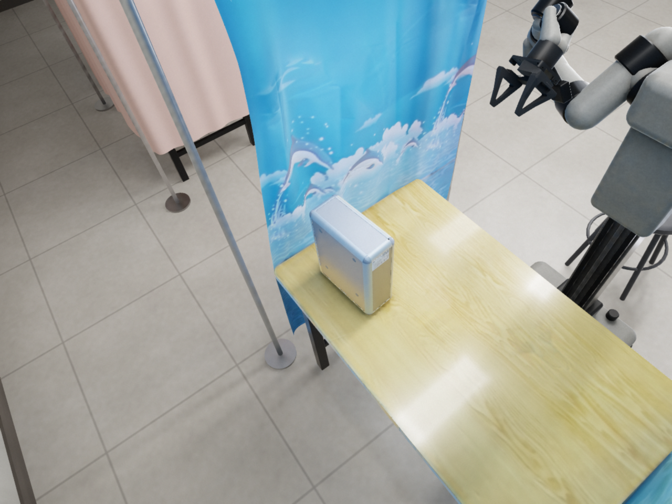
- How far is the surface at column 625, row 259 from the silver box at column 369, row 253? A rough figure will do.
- 0.9 meters
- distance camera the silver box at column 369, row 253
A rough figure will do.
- 1.1 meters
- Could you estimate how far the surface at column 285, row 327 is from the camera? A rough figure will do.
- 2.1 meters
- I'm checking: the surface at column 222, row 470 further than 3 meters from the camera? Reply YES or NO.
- NO
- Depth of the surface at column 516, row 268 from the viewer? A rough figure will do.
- 1.3 meters
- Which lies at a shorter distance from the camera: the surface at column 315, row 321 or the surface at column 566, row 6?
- The surface at column 566, row 6
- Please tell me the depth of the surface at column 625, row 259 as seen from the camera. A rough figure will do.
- 1.5 meters
